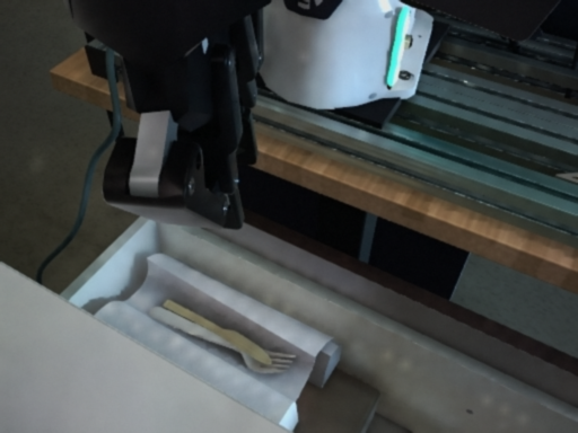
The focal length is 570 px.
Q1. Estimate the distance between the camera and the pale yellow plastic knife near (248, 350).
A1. 61.2 centimeters.

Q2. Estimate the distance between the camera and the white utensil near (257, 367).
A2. 61.1 centimeters.

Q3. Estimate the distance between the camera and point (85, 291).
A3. 62.4 centimeters.

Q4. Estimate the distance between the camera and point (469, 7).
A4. 10.9 centimeters.

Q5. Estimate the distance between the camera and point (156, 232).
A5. 70.7 centimeters.

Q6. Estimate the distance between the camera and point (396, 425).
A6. 71.2 centimeters.

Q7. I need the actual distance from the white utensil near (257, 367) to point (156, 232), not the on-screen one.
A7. 21.5 centimeters.

